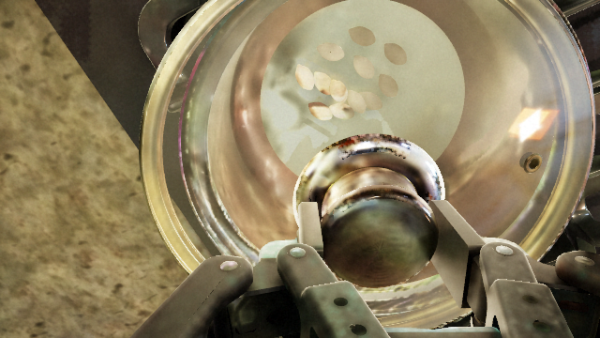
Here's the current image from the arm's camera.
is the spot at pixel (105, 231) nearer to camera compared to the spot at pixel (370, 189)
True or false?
false

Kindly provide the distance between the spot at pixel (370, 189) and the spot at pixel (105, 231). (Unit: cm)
32.5 centimetres

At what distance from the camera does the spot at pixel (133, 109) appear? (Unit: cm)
34.7 centimetres

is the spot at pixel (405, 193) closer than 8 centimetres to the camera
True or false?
false

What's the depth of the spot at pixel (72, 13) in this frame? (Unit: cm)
31.5 centimetres

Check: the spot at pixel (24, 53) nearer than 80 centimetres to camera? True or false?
true

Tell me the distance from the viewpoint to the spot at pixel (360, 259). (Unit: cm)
15.6 centimetres

